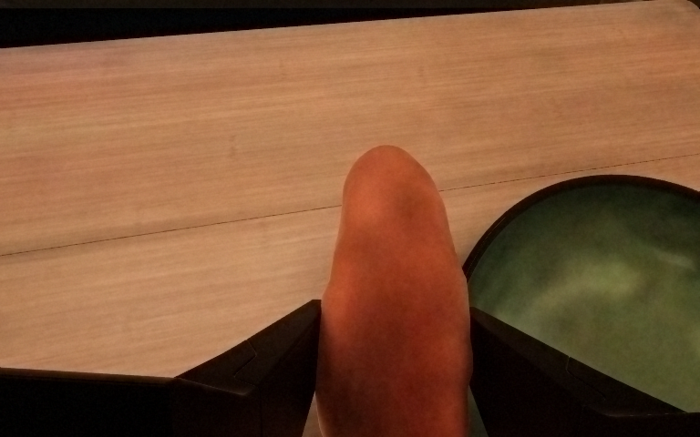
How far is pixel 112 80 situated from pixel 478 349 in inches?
10.18

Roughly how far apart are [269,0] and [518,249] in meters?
0.433

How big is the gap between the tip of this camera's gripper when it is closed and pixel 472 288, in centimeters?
7.1

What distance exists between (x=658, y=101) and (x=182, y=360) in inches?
13.95

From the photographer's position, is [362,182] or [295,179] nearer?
[362,182]

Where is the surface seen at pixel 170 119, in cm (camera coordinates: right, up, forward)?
(-11.1, 6.1, 21.8)

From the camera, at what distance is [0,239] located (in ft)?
0.602

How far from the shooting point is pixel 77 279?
0.180 metres

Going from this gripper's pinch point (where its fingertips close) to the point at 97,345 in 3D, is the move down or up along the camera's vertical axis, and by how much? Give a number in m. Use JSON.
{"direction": "down", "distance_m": 0.030}

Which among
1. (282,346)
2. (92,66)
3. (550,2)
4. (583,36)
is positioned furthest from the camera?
(550,2)

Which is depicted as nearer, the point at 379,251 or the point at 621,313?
the point at 379,251

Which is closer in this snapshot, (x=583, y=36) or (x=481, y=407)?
(x=481, y=407)

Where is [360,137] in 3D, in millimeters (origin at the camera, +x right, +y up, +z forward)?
(7, 51, 225)

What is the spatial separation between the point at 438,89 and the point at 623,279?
0.160 metres

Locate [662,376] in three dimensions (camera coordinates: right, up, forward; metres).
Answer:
(0.158, -0.080, 0.178)

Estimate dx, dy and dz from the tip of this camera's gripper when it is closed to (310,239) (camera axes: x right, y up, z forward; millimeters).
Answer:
(-33, 19, 91)

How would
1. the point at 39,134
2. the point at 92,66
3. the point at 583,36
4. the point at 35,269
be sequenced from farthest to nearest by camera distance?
the point at 583,36 > the point at 92,66 > the point at 39,134 > the point at 35,269

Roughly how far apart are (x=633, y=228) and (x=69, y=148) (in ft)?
1.044

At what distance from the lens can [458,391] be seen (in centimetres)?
8.1

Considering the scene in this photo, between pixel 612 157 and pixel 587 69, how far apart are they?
75 millimetres

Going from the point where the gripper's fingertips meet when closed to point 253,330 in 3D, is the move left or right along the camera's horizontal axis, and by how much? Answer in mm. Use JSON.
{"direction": "left", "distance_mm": 59}

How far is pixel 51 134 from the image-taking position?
20.7cm

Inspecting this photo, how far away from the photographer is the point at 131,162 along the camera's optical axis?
205mm

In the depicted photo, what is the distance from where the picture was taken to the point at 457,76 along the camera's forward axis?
250 millimetres

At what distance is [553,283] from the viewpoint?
18.9 centimetres

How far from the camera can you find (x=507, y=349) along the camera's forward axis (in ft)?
0.245

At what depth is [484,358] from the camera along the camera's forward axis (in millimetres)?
85
